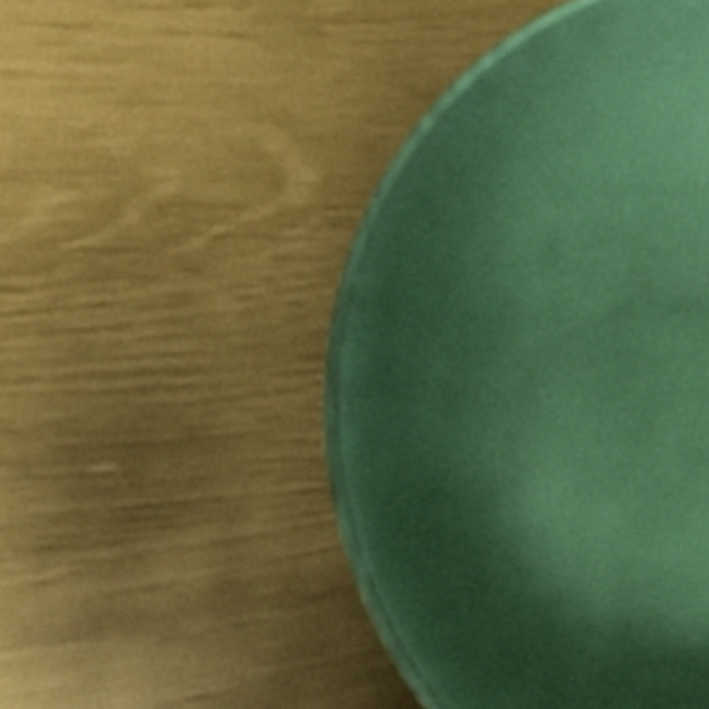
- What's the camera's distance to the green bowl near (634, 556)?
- ~22.0 centimetres
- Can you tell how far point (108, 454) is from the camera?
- ~22.7 centimetres
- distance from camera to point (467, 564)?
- ~21.0 centimetres
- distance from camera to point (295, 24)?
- ~25.1 centimetres
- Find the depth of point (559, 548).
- ~22.0 centimetres
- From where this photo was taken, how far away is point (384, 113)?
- ~24.7 centimetres
